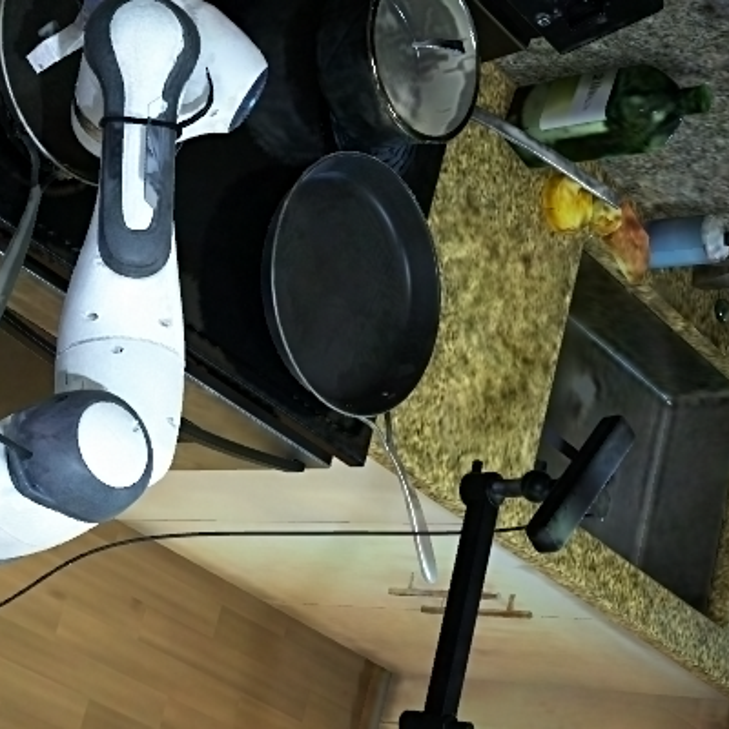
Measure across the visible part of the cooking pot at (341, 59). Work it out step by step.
Actual size ≈ 18.8 cm
Edges: (324, 4), (399, 145)
Size in the image = √((399 − 324)² + (145 − 4)²) = 160 px
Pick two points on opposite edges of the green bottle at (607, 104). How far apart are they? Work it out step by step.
Actual size ≈ 11.8 cm
Edges: (602, 69), (615, 156)
Size in the image = √((615 − 602)² + (156 − 69)²) = 88 px
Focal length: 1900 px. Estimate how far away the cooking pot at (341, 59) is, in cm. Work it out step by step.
Depth = focal length × actual size ÷ size in the image = 1900 × 18.8 ÷ 160 = 223.2 cm
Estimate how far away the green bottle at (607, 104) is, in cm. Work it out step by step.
Depth = focal length × actual size ÷ size in the image = 1900 × 11.8 ÷ 88 = 254.8 cm
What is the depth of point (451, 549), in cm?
282.3
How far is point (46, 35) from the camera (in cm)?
180.7
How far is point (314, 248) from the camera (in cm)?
222.9
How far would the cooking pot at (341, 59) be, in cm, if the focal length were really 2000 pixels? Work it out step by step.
Depth = focal length × actual size ÷ size in the image = 2000 × 18.8 ÷ 160 = 235.0 cm
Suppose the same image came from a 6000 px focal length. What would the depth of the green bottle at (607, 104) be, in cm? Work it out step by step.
Depth = focal length × actual size ÷ size in the image = 6000 × 11.8 ÷ 88 = 804.5 cm
